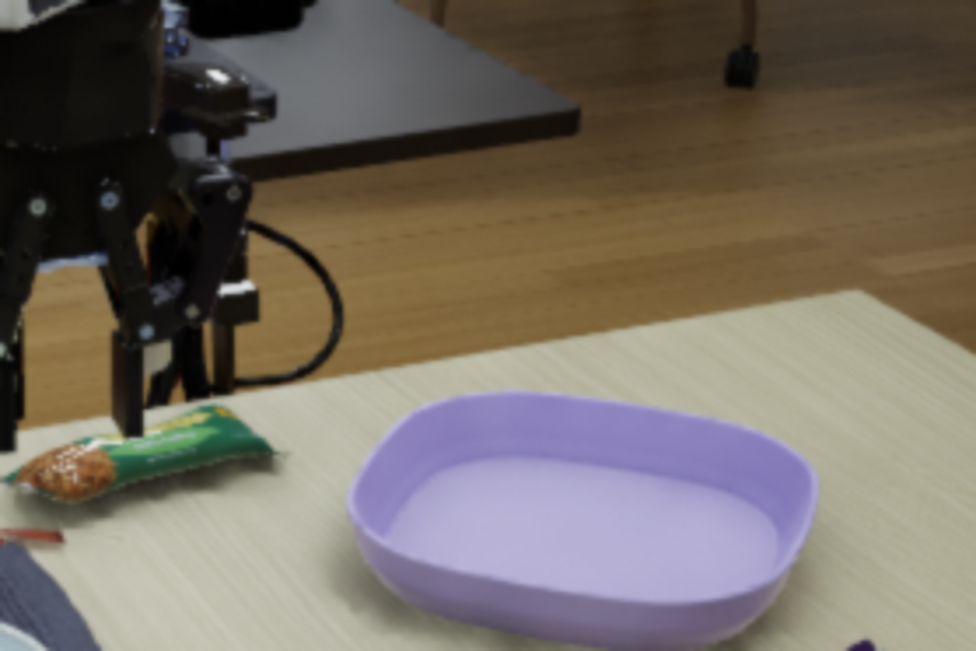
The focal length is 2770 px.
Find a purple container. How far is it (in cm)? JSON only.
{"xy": [659, 558], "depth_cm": 113.4}
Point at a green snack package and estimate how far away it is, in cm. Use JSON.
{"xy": [183, 442], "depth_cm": 118.8}
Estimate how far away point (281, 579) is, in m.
1.126
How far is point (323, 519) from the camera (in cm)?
117.5
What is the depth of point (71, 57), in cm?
93.8
